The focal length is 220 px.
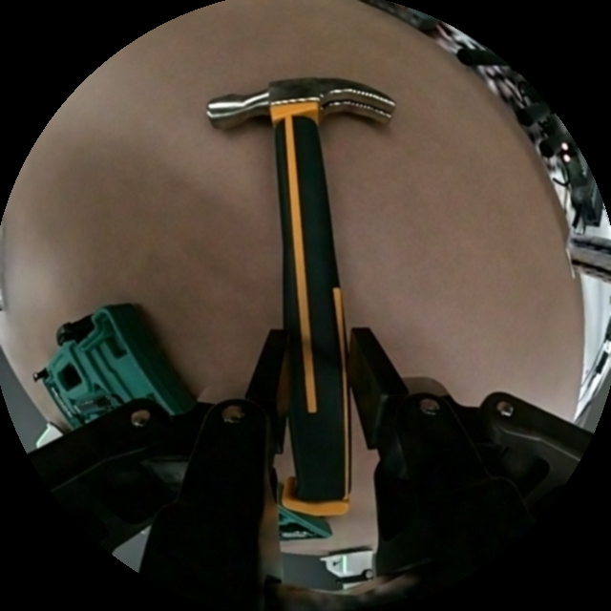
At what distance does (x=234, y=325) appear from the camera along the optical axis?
0.507ft

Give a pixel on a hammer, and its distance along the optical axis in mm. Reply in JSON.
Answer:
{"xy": [317, 309], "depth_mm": 85}

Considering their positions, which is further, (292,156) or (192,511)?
(292,156)

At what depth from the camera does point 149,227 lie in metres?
0.131

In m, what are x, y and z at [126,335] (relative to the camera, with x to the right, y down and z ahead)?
(-0.132, 0.022, 0.121)

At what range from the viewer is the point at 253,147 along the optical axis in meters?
0.117

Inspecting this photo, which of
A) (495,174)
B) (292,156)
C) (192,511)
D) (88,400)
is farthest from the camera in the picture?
(88,400)

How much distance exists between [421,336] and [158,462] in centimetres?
17.9

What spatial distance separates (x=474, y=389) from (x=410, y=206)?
8.12 inches

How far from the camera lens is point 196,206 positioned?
0.128 metres

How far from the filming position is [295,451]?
87mm

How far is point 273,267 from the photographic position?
0.466ft

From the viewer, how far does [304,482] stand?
0.086m

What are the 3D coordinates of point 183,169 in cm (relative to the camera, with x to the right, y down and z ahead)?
(-8.8, -9.9, 11.9)

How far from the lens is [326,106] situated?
9.4cm

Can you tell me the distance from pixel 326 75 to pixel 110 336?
284 mm

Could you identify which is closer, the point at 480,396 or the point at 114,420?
the point at 114,420

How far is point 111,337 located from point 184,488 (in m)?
0.207
